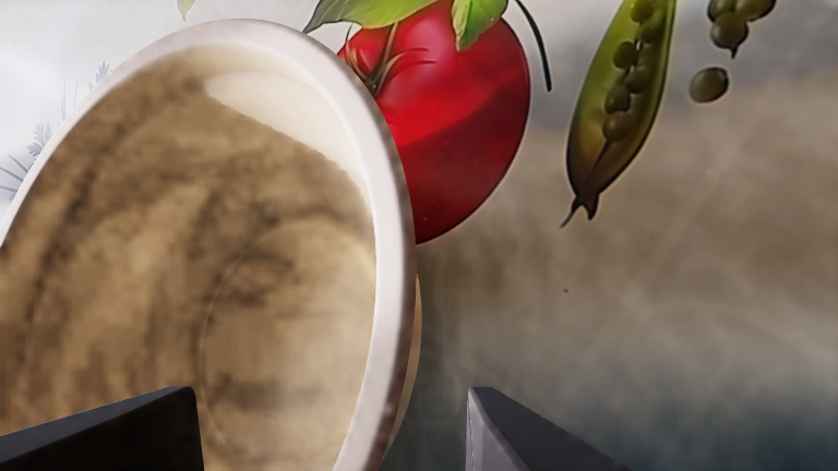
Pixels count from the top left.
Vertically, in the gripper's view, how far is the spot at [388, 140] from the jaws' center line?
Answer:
Around 28 mm up, I think.
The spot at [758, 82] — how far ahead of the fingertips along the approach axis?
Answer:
Something like 68 mm.
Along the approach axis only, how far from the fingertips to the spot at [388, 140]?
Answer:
Something like 45 mm.
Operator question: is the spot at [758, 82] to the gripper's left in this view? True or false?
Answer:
False
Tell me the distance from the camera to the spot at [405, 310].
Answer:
The camera is 97 mm from the spot at [405, 310].
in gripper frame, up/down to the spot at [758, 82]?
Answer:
36 mm up in the wrist view.
